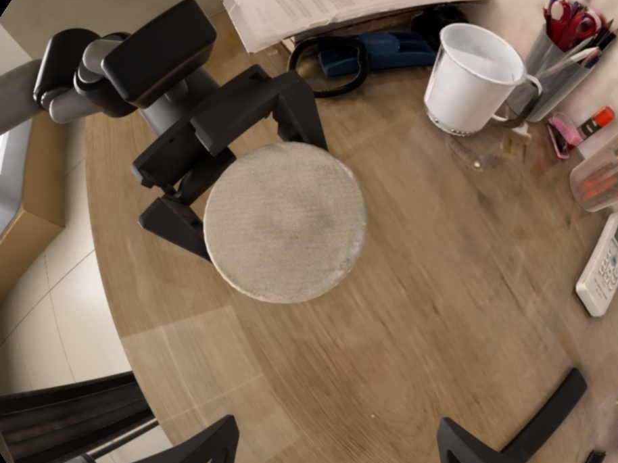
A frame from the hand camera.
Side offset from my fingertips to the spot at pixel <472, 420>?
right: 12.3cm
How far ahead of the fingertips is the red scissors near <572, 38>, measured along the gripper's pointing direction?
12.9cm
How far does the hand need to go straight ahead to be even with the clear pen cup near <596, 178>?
14.4cm
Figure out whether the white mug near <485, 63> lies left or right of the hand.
right
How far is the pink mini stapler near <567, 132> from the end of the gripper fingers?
37.1cm
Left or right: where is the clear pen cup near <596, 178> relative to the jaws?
right
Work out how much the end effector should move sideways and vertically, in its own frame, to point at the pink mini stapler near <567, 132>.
right: 26.9cm and up: 17.6cm
